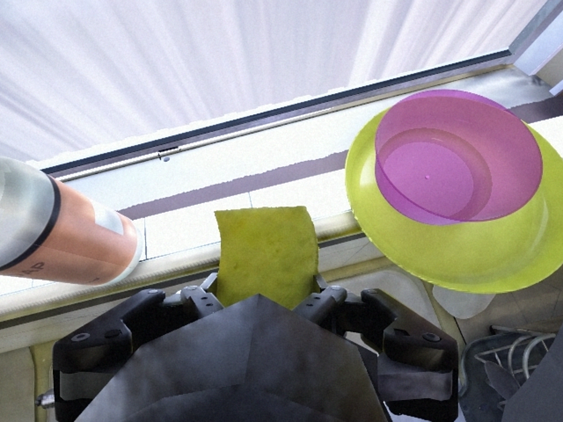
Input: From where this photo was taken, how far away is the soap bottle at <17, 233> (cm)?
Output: About 13.5 cm
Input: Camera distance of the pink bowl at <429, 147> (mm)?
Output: About 258 mm
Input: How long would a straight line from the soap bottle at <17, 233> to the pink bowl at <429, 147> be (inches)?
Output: About 12.6 in
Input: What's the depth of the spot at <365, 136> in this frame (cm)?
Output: About 25.7 cm
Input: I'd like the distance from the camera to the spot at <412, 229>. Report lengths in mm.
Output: About 232 mm
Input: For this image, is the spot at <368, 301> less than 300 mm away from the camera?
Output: Yes
